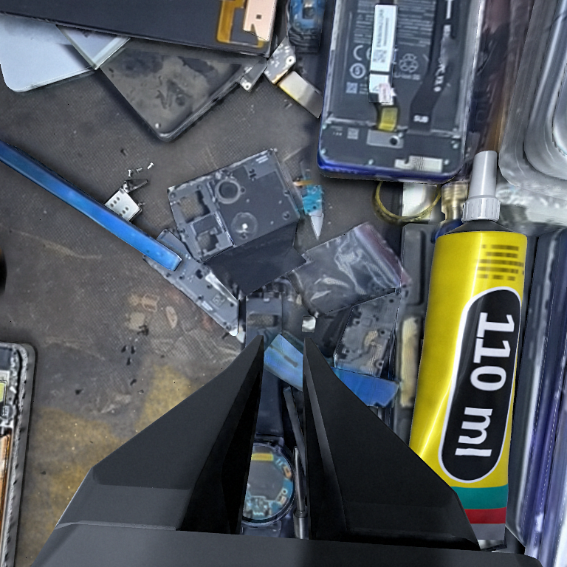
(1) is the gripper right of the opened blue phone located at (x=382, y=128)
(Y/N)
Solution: N
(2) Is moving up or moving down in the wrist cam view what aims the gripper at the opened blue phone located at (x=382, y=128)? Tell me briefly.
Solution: Up from the camera's view.
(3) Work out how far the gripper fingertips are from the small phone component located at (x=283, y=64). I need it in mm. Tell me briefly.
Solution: About 156 mm from the small phone component located at (x=283, y=64).
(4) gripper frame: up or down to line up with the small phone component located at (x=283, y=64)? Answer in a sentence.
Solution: In the gripper frame, the vertical direction toward the small phone component located at (x=283, y=64) is up.
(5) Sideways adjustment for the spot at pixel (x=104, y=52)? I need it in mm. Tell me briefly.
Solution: For the spot at pixel (x=104, y=52): 105 mm left.
